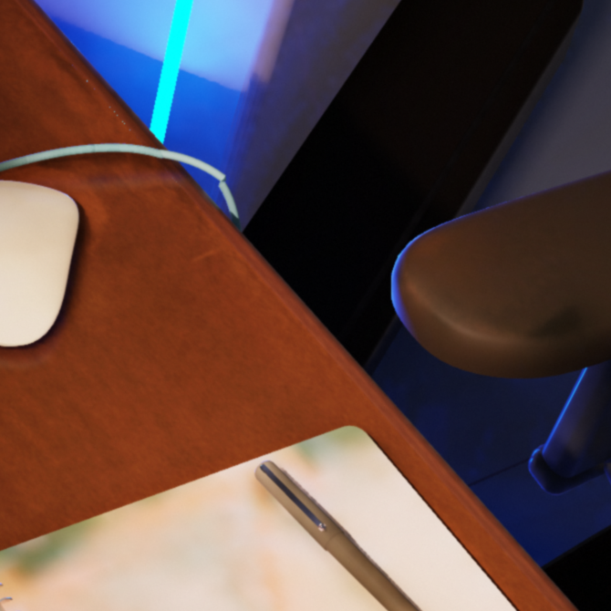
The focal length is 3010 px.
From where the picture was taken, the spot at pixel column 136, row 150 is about 1.54 m away.
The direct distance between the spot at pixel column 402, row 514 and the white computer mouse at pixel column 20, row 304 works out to 0.21 m.
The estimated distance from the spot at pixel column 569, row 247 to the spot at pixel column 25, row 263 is 0.33 m.
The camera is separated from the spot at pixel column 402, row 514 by 1.40 m.
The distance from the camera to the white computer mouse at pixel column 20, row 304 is 1.44 m.
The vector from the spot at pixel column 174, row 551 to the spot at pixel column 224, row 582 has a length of 0.03 m.
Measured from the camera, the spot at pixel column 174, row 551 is 1.36 m away.
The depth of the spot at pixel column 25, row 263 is 1.46 m.
